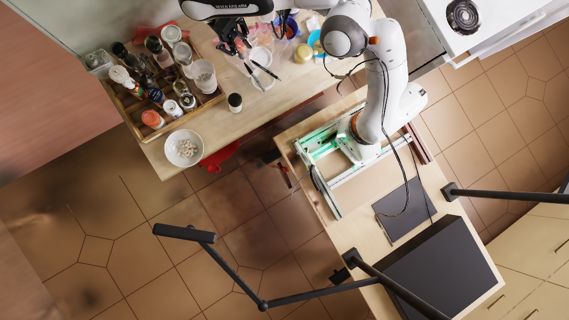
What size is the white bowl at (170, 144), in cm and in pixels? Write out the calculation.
Actual size ≈ 14.5 cm
Edges: (170, 162), (197, 134)
Apparent size = √((197 - 170)² + (162 - 134)²) = 39 px
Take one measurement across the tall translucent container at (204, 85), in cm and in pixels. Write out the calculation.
Actual size ≈ 8.2 cm
Edges: (193, 80), (215, 72)
Apparent size = √((215 - 193)² + (80 - 72)²) = 23 px
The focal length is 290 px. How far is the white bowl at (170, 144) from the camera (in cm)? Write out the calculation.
Distance = focal length × actual size / apparent size = 290 × 14.5 / 39 = 107.8 cm
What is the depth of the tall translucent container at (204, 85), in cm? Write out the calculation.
Distance = focal length × actual size / apparent size = 290 × 8.2 / 23 = 103.4 cm
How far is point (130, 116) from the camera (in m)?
1.10
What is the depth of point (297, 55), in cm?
116.6
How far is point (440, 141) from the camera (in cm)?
231.4
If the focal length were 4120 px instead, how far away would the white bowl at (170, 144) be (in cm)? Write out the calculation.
Distance = focal length × actual size / apparent size = 4120 × 14.5 / 39 = 1531.8 cm
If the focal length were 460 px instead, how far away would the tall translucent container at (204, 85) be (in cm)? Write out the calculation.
Distance = focal length × actual size / apparent size = 460 × 8.2 / 23 = 164.0 cm
